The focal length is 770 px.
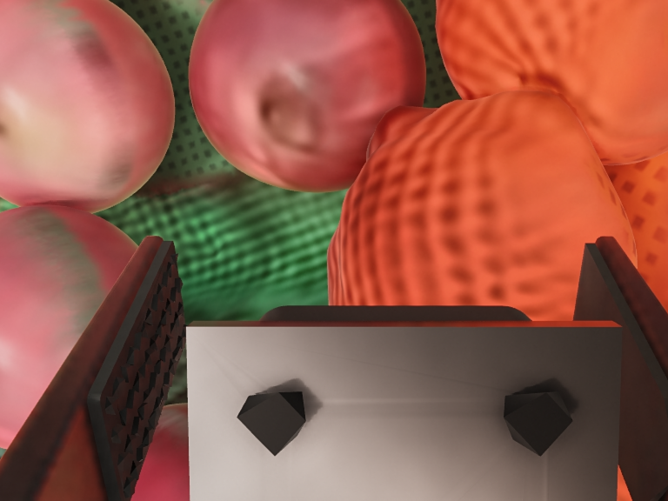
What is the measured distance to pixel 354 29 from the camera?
0.785 ft

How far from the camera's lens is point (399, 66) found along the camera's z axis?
24.8 centimetres

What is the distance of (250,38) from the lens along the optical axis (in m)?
0.24

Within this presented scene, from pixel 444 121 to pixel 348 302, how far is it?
0.207 ft

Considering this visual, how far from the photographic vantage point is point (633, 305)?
0.437 ft

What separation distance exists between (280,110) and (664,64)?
0.12m

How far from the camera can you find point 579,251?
210 millimetres

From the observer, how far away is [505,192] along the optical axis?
205mm

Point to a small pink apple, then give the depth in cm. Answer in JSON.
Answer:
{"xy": [29, 73], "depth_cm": 24.2}

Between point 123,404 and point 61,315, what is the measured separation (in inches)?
4.53

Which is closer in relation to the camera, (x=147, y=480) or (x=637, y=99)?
(x=637, y=99)

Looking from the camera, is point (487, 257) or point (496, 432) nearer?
point (496, 432)

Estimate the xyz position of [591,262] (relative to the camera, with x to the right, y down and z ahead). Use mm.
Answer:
(51, 2, 149)

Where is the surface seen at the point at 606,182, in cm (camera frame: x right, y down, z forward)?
(7.8, -2.0, 21.8)

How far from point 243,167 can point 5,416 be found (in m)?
0.11

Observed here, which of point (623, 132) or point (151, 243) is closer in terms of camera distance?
point (151, 243)

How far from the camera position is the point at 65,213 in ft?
0.84

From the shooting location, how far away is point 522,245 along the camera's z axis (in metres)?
0.21
